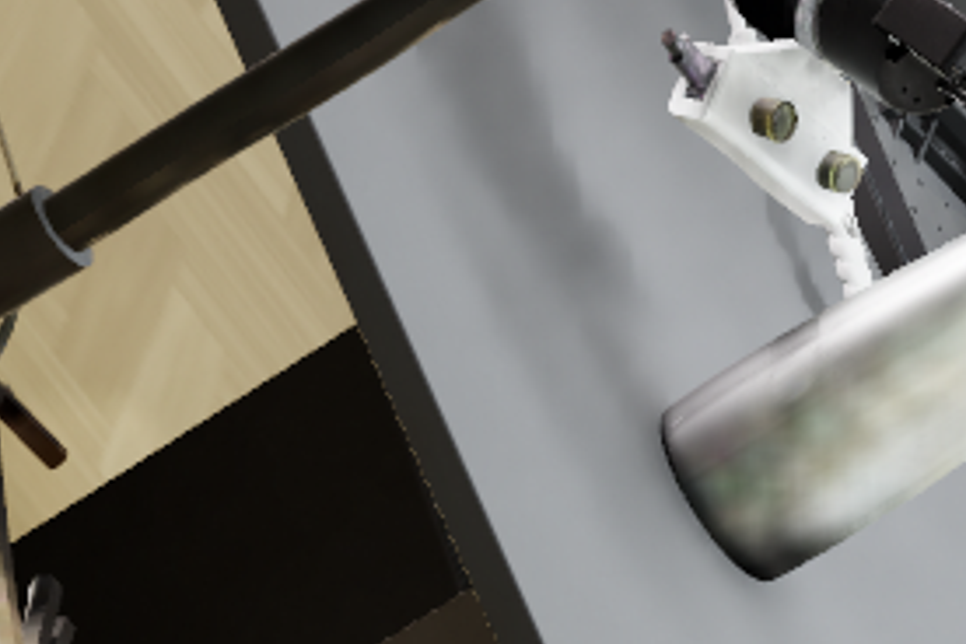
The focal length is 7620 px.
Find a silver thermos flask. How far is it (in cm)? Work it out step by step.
Position in the image: (841, 404)
Edge pixels: (860, 291), (957, 464)
Apparent span = sqrt((957 - 860)**2 + (464 - 291)**2) = 198 px
Actual span ~ 8.9 cm
Distance = focal length * actual span / apparent span = 7620 * 8.9 / 198 = 342.5 cm
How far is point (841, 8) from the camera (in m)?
3.488
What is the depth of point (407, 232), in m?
3.304
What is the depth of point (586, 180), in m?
3.570
